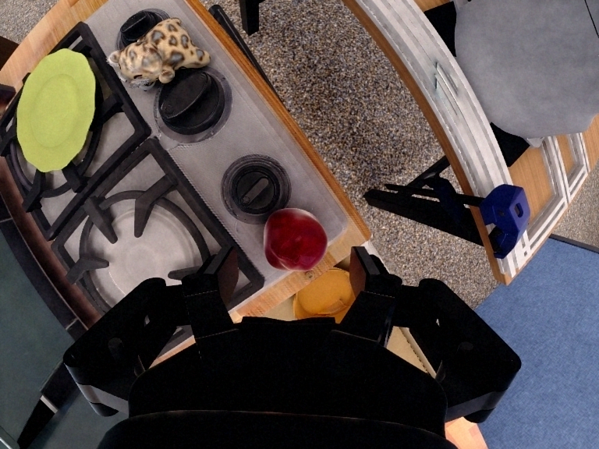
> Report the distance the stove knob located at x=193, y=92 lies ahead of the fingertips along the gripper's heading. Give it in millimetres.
29 millimeters
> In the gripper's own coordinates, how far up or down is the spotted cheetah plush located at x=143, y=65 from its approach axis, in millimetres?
up: 121 millimeters
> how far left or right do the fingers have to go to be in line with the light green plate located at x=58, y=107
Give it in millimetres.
left: 171 millimeters
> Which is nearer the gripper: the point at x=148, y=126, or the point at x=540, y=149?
the point at x=148, y=126
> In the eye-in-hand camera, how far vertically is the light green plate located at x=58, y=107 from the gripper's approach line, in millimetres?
up: 108 millimeters
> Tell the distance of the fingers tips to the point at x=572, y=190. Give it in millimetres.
381 millimeters
